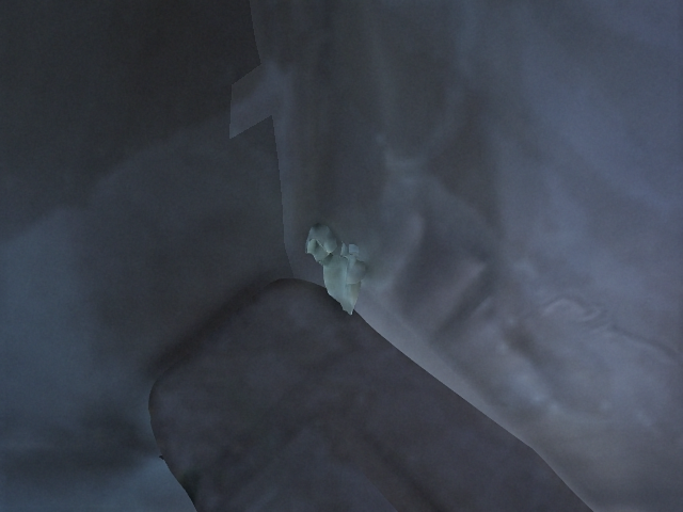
farther from camera (the spot at pixel (600, 121) vs the spot at pixel (561, 332)): spot at pixel (561, 332)
estimated depth of the spot at pixel (642, 354) (centimeters): 17.8
the spot at pixel (171, 163) camera distance (centimeters): 19.6
camera range to the spot at pixel (447, 484) (centimeters): 23.8
the spot at pixel (501, 493) distance to camera (centimeters): 22.9
distance camera to the spot at pixel (232, 159) (centimeters): 22.3
spatial distance the spot at pixel (171, 163) to the spot at pixel (561, 332) (centimeters): 16.8
